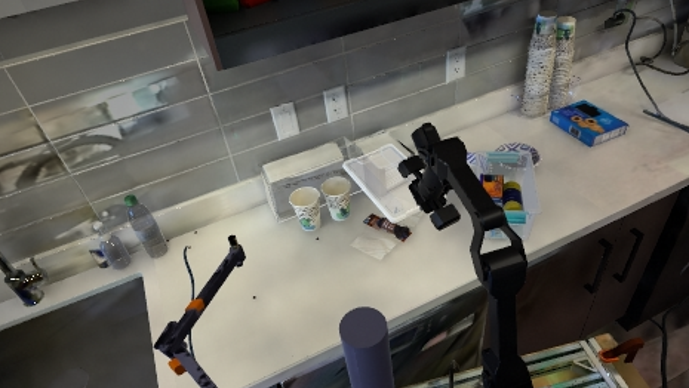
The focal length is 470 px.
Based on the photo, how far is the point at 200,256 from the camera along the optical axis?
1.395 meters

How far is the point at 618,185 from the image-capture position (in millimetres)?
1409

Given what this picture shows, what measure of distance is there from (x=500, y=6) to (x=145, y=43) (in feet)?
3.525

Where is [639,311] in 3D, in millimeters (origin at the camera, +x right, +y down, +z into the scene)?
(1175, 469, 1862)

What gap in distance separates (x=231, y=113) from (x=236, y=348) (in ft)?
2.079

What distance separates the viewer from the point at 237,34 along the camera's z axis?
0.895 meters

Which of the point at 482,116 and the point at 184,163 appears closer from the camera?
the point at 184,163

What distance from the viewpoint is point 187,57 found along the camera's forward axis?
119.9cm

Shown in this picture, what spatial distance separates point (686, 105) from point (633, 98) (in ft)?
0.560

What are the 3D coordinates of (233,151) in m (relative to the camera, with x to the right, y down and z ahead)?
(-0.330, -0.126, 1.407)

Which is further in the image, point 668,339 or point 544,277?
point 668,339

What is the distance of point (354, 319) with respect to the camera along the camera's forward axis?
1.133ft

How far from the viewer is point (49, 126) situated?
1.159 meters

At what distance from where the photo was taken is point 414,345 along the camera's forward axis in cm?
125.5

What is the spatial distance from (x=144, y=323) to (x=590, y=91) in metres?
1.799

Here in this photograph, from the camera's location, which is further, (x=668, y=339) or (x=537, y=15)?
(x=668, y=339)

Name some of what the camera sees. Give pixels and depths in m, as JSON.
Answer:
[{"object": "clear bottle", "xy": [151, 233], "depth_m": 1.350}, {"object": "paper cup", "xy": [335, 191], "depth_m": 1.446}, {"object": "blue cardboard box", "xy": [583, 122], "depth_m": 1.604}, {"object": "soap bottle", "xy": [117, 259], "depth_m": 1.365}]

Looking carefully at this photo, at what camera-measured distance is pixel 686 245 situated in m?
1.646
